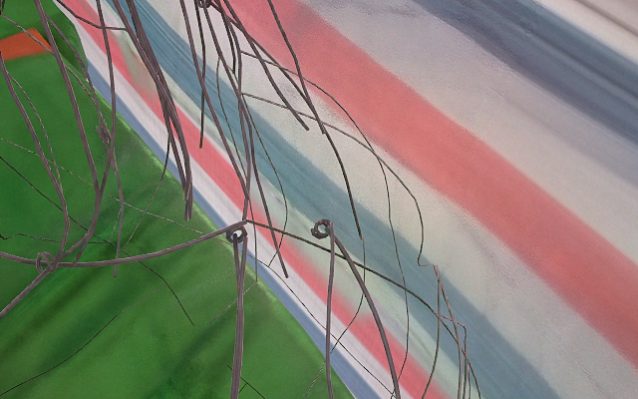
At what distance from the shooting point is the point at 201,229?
0.538 m

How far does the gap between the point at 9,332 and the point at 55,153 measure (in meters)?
0.174

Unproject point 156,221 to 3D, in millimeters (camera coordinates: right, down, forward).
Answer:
(-130, 18, 539)

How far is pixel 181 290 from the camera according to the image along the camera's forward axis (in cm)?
50.1

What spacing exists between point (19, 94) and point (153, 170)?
0.515ft

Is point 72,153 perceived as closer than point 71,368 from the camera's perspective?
No

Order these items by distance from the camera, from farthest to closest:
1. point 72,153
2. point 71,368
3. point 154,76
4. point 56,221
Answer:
1. point 72,153
2. point 56,221
3. point 71,368
4. point 154,76

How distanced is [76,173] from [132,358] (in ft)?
0.594

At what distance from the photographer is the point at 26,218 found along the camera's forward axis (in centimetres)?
53.0

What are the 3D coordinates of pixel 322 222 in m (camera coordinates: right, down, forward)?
(0.001, 0.008, 0.217)

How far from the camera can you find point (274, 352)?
1.561 ft

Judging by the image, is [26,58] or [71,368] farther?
[26,58]

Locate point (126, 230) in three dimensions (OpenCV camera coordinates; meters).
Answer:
(-0.151, 0.025, 0.528)

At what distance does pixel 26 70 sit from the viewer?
25.13 inches

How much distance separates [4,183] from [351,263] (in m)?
0.432

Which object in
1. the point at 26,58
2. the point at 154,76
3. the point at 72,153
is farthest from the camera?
the point at 26,58

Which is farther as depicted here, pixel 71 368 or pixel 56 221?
pixel 56 221

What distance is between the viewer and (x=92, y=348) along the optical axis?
0.465 m

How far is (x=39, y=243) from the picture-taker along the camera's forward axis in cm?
51.6

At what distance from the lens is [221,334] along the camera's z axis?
1.553 feet

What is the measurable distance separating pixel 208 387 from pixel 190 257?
10.7cm

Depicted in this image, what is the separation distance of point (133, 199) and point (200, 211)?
0.055 meters

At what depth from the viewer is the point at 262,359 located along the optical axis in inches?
18.56
